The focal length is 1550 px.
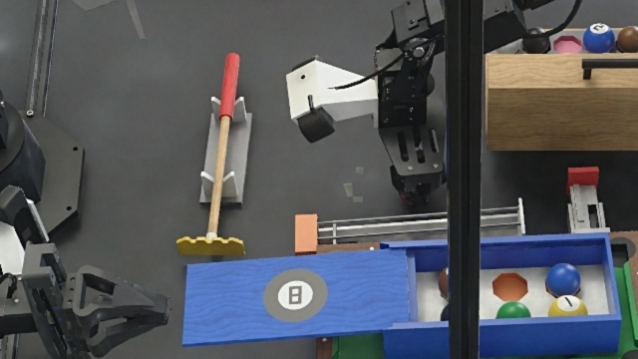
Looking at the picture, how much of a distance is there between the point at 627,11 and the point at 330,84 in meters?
0.461

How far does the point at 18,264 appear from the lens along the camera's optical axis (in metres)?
1.371

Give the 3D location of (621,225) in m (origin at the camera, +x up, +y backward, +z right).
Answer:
(-0.047, -1.552, 0.304)

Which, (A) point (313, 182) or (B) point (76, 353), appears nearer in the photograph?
(B) point (76, 353)

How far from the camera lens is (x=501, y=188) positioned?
5.226 ft

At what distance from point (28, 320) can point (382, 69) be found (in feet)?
1.272

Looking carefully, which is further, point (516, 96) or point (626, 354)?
point (516, 96)

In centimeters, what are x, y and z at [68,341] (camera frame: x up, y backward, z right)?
(-14.2, -135.1, -21.9)

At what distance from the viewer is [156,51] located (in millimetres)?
1757

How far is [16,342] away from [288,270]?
325 millimetres

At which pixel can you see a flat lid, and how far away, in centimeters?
[221, 289], 134.2 centimeters

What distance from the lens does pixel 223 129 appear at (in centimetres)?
162.2

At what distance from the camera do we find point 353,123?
1666 millimetres

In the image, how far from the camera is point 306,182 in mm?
1617

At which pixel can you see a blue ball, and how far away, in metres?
[563,283], 1.330 metres

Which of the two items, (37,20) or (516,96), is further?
(37,20)

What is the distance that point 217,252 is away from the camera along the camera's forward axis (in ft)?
5.055

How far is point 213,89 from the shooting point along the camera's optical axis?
1712 mm

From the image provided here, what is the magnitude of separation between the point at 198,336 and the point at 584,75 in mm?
447
